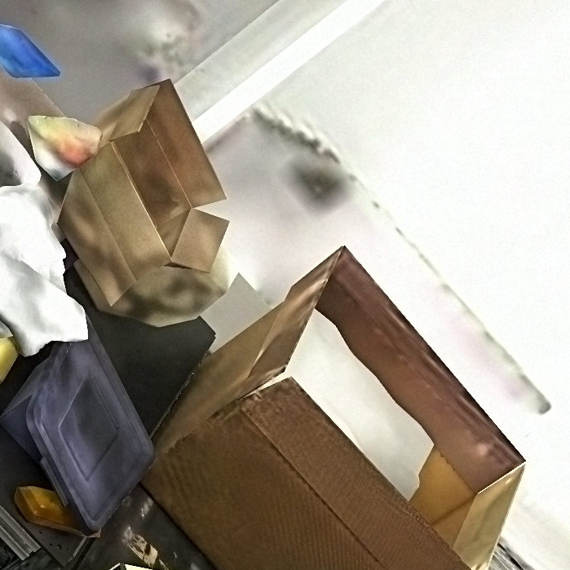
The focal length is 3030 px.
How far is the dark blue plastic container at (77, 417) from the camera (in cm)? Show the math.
Physical size ≈ 26.9 cm
Opposite edges: (48, 358), (121, 503)
Apparent size = √((121 - 48)² + (503 - 358)²) = 162 px
Distance from the camera = focal length · physical size / apparent size = 3030 · 26.9 / 162 = 503.1 cm
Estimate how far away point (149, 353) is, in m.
5.339
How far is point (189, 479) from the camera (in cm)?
521.4
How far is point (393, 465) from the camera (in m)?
5.344
